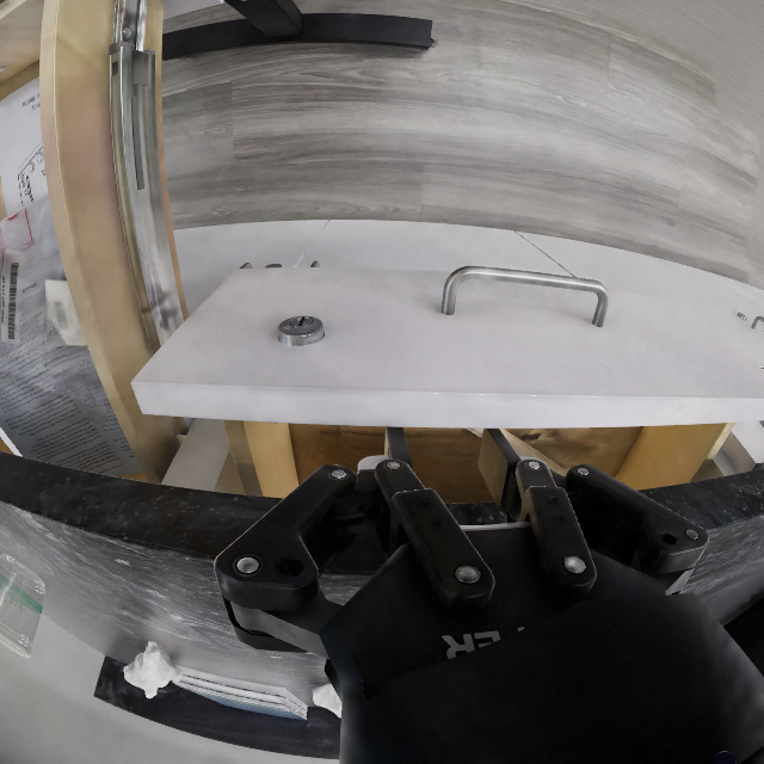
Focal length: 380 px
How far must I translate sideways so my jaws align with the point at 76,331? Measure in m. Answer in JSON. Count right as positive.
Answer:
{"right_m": -0.27}
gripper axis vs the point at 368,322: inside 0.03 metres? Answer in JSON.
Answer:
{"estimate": false}
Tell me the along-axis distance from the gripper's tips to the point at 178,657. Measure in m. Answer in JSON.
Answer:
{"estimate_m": 0.05}
